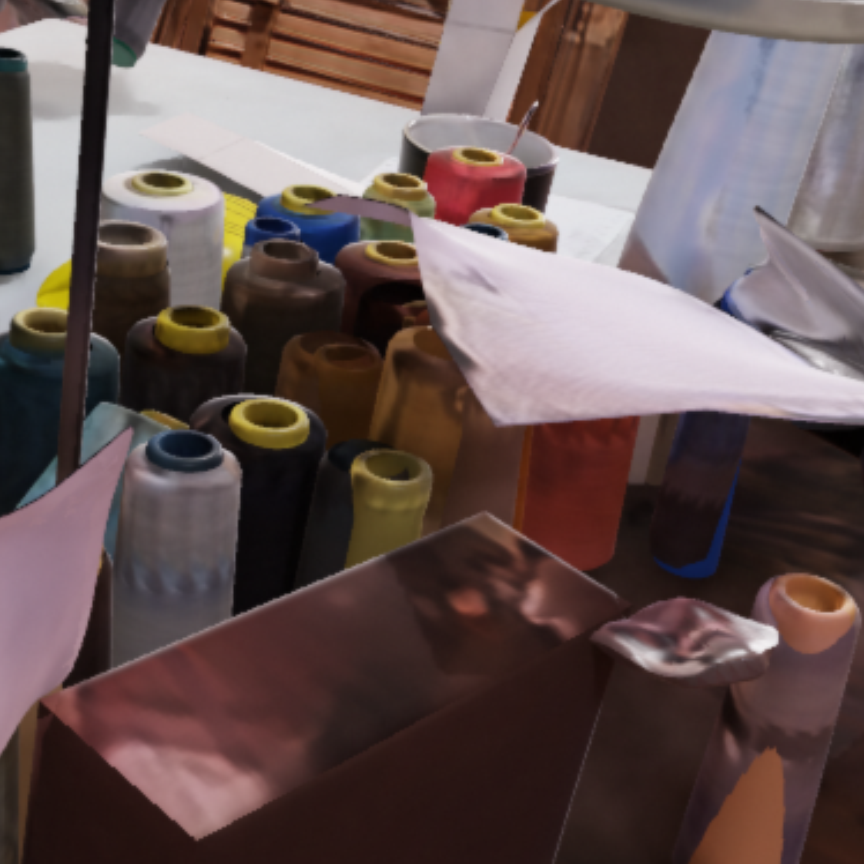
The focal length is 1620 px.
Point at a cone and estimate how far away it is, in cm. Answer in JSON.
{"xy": [763, 775], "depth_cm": 46.0}
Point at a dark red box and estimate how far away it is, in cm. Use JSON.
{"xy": [444, 751], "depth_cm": 39.3}
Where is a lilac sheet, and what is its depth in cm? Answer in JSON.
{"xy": [537, 322], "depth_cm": 48.2}
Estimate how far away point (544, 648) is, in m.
0.416
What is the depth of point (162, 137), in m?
0.973
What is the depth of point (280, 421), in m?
0.509
